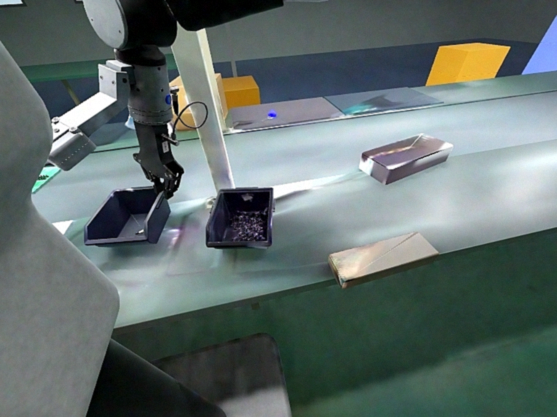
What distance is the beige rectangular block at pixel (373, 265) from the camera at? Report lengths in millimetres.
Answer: 406
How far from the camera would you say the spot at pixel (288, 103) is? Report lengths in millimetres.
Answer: 1158
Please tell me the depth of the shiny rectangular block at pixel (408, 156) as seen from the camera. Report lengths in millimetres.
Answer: 630
